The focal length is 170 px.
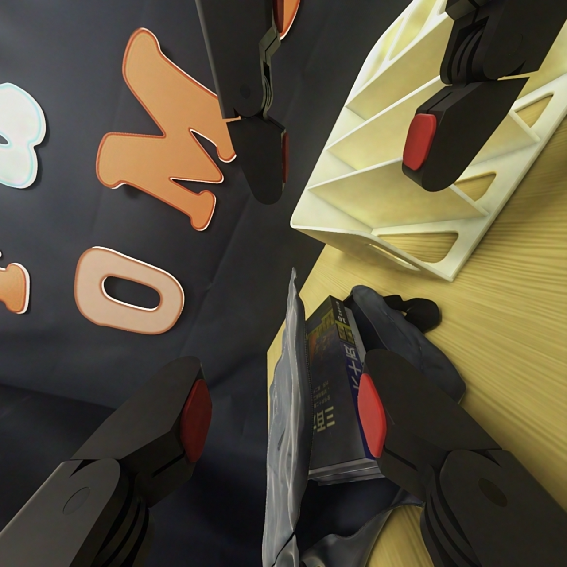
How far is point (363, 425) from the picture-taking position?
0.103 meters

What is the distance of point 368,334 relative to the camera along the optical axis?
0.299m

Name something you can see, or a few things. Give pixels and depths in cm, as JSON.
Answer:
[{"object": "grey white book", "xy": [374, 473], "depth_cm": 19.8}, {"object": "grey schoolbag", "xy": [360, 510], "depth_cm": 20.2}]

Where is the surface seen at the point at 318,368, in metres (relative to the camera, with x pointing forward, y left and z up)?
(0.278, -0.056, -0.136)

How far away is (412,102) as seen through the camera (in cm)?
21.4

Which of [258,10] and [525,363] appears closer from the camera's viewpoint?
[258,10]

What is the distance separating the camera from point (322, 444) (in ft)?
0.685

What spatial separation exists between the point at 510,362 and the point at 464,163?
16.8cm

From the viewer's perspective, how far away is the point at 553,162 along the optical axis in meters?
0.178

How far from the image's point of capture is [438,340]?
0.671ft

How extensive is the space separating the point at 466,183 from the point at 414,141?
22.2 centimetres

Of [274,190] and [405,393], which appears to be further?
[274,190]

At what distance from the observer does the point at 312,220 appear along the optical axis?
403mm

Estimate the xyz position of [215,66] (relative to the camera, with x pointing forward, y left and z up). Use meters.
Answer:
(0.095, 0.037, 0.118)

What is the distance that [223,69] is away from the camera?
0.312ft

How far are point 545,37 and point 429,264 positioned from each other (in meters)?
0.209

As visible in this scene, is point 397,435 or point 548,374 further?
point 548,374

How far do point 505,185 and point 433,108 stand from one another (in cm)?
18.9
